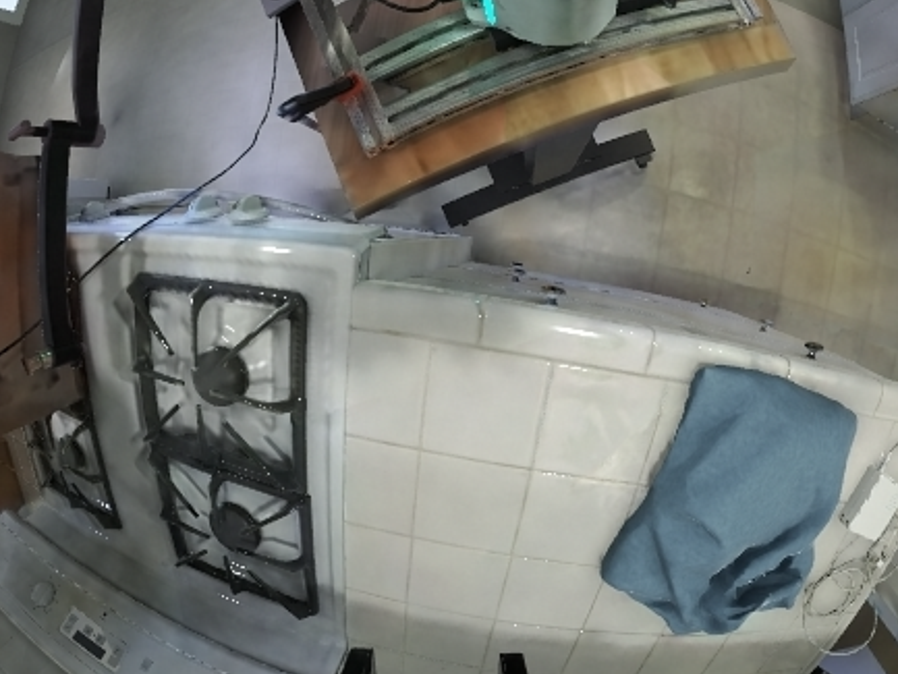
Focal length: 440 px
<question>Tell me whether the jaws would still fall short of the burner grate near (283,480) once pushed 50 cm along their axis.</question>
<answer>Nope.</answer>
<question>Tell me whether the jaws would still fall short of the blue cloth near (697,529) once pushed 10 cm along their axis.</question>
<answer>Yep.</answer>
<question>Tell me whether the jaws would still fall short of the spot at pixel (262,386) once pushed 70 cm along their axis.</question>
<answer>Nope.</answer>
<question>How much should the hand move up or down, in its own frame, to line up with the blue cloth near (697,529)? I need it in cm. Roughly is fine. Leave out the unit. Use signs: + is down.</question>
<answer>7</answer>
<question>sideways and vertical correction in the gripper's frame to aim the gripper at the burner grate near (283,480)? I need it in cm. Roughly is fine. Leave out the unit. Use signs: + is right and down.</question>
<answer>[-19, 5]</answer>
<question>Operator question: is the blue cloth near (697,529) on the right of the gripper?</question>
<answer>Yep.</answer>
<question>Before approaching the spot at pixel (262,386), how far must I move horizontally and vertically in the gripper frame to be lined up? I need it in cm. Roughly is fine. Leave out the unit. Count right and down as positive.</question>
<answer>[-22, -5]</answer>
